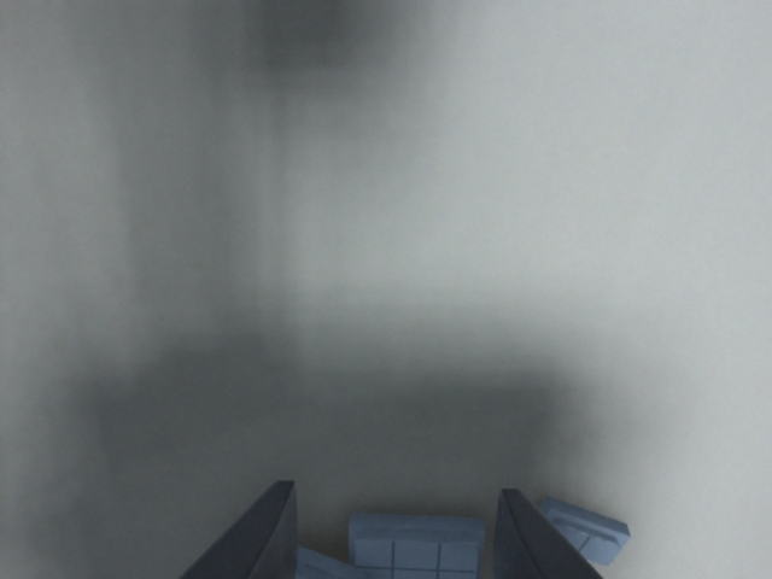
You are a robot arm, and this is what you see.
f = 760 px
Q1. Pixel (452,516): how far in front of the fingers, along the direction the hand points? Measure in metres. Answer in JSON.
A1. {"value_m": 0.015}

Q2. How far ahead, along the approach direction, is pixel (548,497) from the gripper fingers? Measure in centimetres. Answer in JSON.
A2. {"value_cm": 1.5}

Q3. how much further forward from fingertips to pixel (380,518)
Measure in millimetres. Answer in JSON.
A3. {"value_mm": 14}

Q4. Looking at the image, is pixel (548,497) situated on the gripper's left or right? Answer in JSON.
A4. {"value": "right"}

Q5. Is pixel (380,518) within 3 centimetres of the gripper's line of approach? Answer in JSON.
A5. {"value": true}

